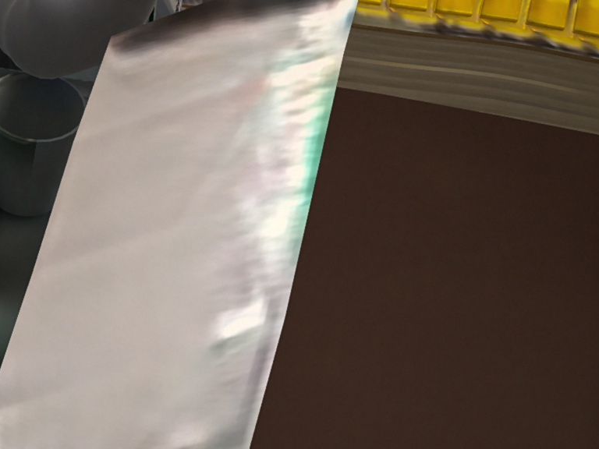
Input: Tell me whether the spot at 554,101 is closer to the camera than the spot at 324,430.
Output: No.
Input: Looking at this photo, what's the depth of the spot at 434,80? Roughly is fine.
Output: Approximately 2.1 metres.
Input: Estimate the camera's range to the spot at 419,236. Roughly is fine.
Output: Approximately 1.6 metres.
